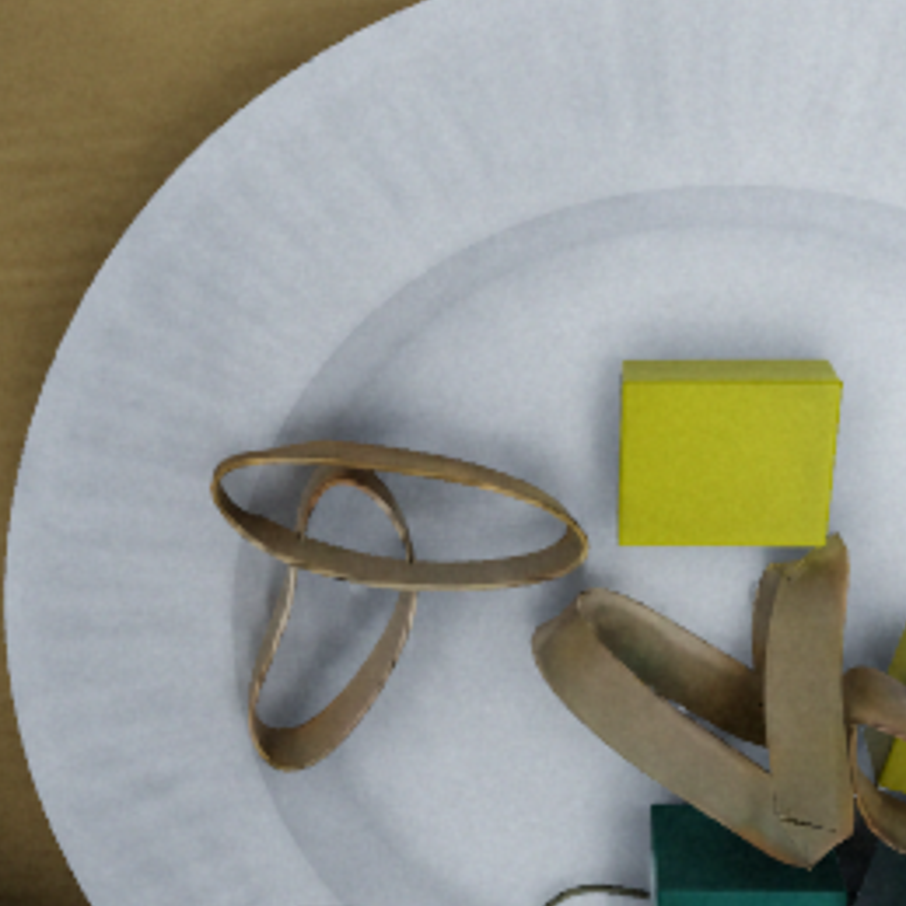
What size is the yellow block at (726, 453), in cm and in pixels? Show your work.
True size ≈ 3.2 cm
Opposite edges: (619, 453), (835, 453)
Size in the image = 835 − 619 = 216 px
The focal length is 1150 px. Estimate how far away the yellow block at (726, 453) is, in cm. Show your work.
Depth = focal length × true size ÷ size in the image = 1150 × 3.2 ÷ 216 = 17.0 cm
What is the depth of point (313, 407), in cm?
17.3
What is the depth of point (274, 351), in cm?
16.3
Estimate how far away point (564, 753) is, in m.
0.207
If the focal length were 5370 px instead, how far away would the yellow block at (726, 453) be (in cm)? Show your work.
Depth = focal length × true size ÷ size in the image = 5370 × 3.2 ÷ 216 = 79.6 cm
